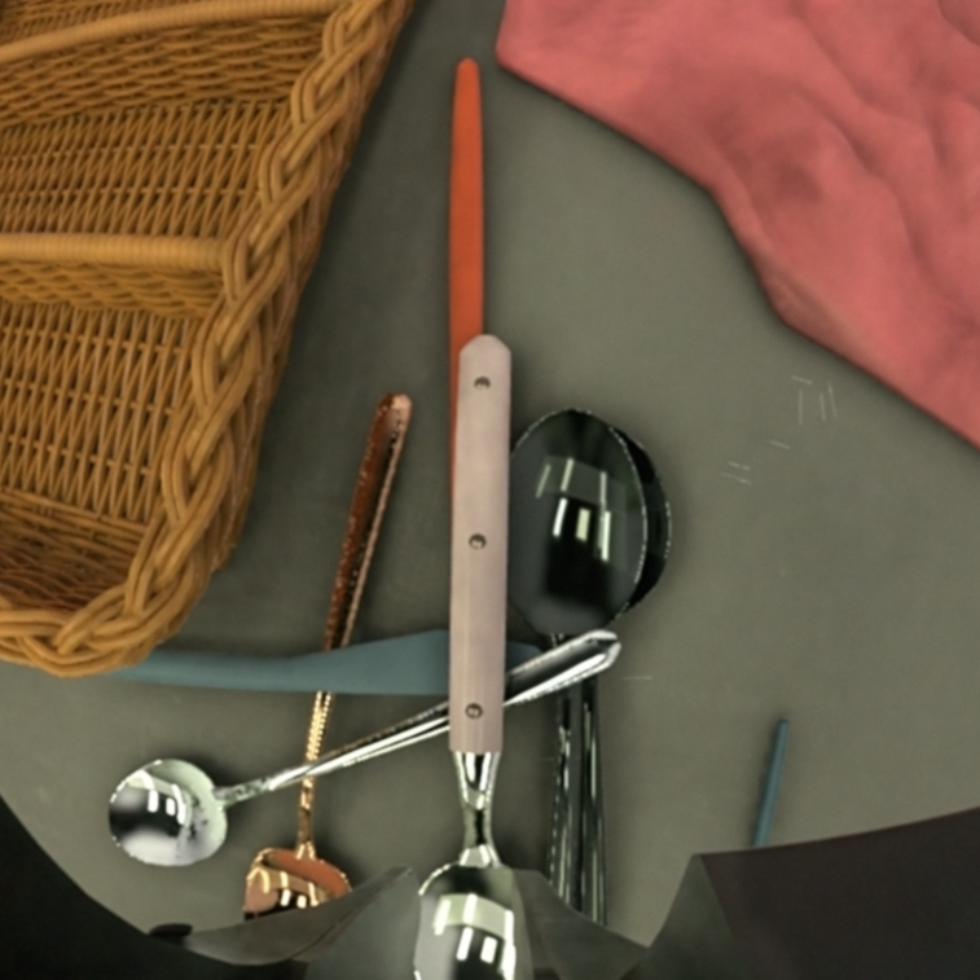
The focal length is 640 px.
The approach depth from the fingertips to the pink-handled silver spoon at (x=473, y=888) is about 3cm.
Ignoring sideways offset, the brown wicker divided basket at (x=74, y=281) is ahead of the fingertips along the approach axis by 9cm.
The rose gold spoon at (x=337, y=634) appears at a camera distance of 16cm.
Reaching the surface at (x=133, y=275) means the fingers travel 10cm left, 11cm up and 8cm forward.
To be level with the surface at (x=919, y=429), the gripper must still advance 10cm.
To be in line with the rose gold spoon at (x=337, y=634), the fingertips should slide 4cm left.
